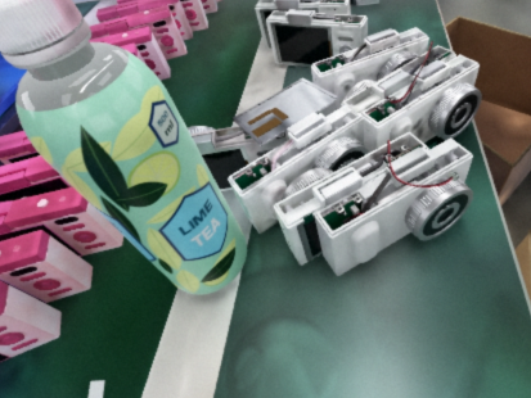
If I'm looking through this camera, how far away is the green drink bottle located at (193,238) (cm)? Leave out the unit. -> 21.2
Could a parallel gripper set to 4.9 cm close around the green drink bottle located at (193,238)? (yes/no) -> No
